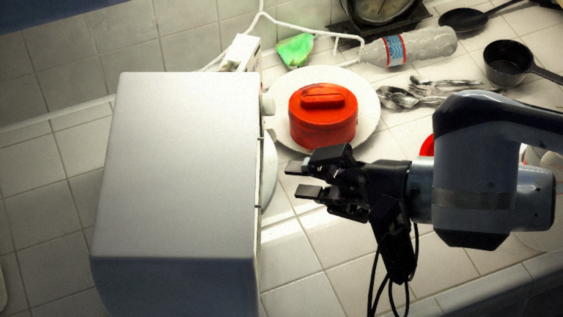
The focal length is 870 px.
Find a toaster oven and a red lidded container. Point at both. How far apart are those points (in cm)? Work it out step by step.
Toaster oven: pixel (157, 255), depth ≈ 115.0 cm
Red lidded container: pixel (311, 116), depth ≈ 146.6 cm
Difference in the image plane ≈ 29.5 cm
Depth difference = 146.6 − 115.0 = 31.6 cm
Total distance = √(difference in the image plane² + depth difference²) = √(29.5² + 31.6²) = 43.2 cm
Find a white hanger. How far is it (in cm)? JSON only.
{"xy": [295, 27], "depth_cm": 157.2}
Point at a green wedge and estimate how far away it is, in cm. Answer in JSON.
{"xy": [296, 58], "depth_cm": 162.5}
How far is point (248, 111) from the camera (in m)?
1.307
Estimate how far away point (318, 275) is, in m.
1.364
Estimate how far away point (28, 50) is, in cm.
145.3
